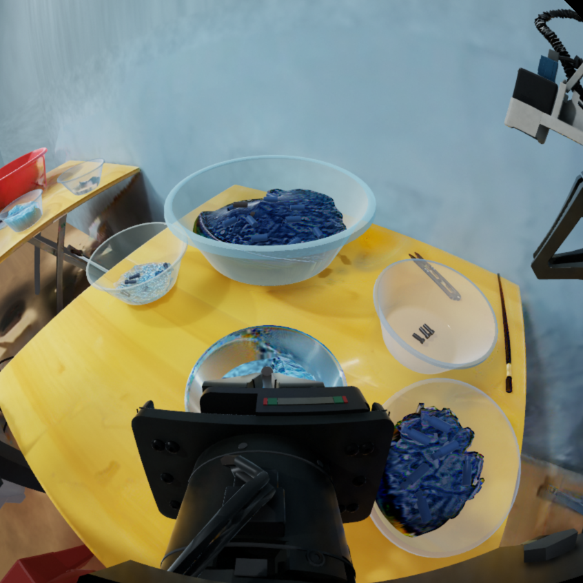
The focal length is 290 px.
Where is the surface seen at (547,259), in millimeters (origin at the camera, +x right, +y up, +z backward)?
(185, 24, -148)

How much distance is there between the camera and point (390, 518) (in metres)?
0.153

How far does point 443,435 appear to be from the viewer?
20.5cm

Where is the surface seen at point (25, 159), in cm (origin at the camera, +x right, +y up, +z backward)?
(-102.2, 52.8, -68.0)

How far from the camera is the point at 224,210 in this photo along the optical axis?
42.9 centimetres

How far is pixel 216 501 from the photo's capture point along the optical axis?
0.062 m

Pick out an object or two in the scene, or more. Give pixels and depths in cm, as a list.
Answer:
- plastic bowl (438,303): 33.3 cm

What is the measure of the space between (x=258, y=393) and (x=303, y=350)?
14.5 centimetres

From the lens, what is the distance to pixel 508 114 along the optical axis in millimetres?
127

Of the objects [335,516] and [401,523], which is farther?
[401,523]

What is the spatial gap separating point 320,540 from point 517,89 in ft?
0.809

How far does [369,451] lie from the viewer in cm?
9.6

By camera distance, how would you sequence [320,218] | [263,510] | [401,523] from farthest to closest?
[320,218] > [401,523] > [263,510]

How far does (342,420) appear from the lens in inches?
3.76

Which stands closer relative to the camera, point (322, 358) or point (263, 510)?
point (263, 510)

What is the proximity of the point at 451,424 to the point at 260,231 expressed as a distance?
1.004 feet

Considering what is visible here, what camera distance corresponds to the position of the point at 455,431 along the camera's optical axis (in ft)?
0.689

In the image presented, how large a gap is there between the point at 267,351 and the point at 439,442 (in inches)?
7.19
